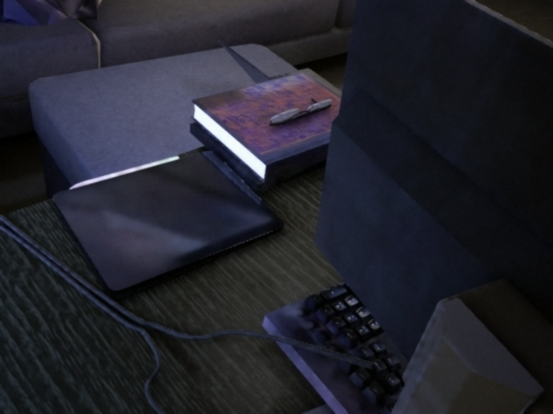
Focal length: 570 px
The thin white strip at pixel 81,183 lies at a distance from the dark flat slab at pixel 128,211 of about 3in.
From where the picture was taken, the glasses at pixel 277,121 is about 35in away.
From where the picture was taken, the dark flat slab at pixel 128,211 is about 30in away.
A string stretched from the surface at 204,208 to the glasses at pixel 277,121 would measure 8in.
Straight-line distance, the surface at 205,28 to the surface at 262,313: 62in.
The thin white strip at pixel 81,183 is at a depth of 31in.
